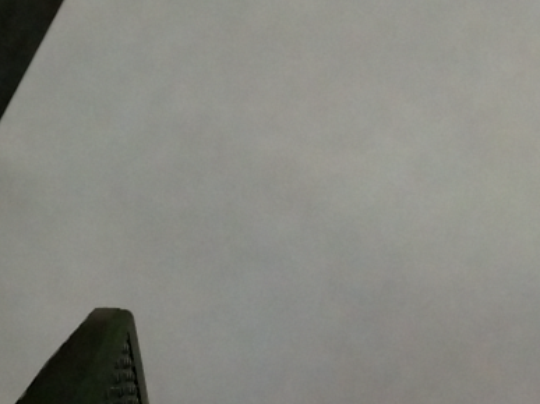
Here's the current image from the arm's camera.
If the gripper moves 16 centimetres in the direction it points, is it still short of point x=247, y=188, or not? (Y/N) N.
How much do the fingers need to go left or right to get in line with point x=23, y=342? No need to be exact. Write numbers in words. Left seven centimetres.
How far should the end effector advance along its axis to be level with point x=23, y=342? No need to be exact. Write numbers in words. Six centimetres.
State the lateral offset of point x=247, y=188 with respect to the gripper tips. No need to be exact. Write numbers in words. Left three centimetres.
